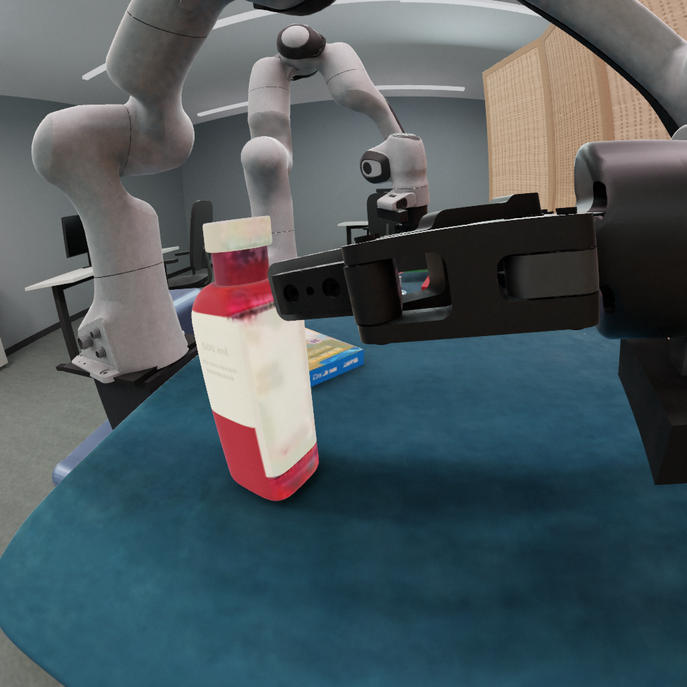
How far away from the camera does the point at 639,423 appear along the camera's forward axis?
0.107 metres

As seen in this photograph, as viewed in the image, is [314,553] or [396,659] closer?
[396,659]

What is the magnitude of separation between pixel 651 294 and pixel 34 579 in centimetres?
35.2

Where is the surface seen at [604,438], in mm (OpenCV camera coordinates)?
(242, 88, 252)

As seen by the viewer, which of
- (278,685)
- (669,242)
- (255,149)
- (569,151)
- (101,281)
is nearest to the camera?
(669,242)

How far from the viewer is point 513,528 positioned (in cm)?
18.7

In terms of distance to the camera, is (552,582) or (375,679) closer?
(375,679)

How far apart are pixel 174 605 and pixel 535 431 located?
0.311 meters

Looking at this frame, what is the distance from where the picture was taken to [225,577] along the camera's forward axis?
16.6 cm

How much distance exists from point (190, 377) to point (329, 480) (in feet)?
0.851

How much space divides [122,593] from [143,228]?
0.419 meters

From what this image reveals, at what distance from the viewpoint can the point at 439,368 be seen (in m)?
0.411

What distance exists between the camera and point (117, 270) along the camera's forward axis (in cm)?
38.6

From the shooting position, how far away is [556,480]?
219 millimetres

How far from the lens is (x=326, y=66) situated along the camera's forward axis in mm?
679

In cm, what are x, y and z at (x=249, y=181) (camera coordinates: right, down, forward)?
(-22.9, -39.4, 76.5)

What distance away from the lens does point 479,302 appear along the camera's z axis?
0.229 feet

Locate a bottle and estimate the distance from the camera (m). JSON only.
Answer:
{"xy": [245, 341], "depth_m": 0.178}
